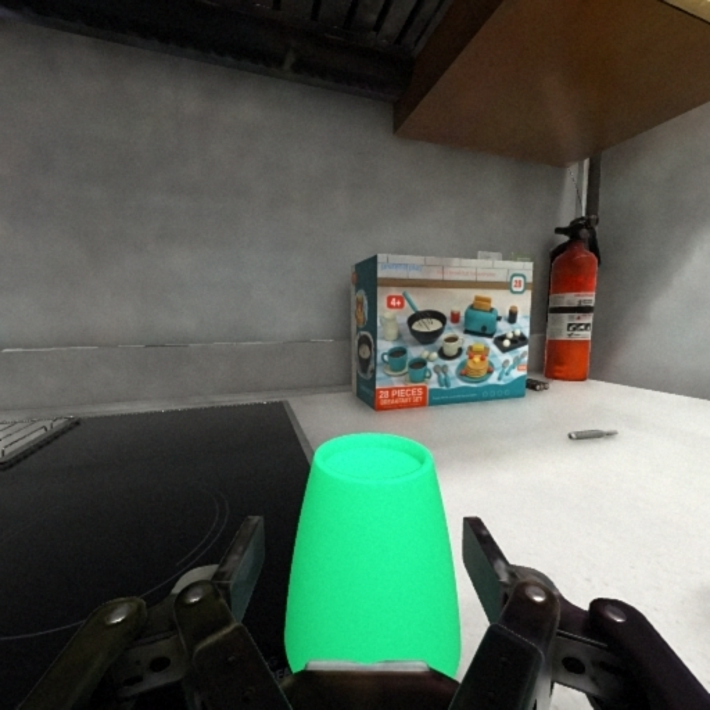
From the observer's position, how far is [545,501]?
0.256m

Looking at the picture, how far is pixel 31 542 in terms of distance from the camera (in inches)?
7.95

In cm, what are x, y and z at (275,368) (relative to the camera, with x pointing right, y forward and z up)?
(-14.7, 59.9, -2.4)

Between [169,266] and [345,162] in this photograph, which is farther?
[345,162]

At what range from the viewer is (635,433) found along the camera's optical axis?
40.2 centimetres

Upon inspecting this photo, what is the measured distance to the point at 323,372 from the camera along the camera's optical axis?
63.0 cm

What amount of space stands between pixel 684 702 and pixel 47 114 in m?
0.780

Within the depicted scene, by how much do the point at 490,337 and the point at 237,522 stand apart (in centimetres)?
46.7

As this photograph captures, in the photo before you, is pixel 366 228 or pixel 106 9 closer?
pixel 106 9

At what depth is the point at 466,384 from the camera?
54.3 cm

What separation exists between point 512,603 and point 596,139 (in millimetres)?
871

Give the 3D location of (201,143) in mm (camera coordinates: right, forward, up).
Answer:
(-254, 539, 350)

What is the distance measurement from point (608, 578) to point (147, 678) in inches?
8.65

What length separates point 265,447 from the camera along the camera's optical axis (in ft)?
1.148

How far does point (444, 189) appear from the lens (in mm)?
691

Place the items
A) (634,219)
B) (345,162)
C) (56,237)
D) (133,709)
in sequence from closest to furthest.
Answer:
(133,709) < (56,237) < (345,162) < (634,219)

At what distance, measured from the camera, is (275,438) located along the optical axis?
0.374m
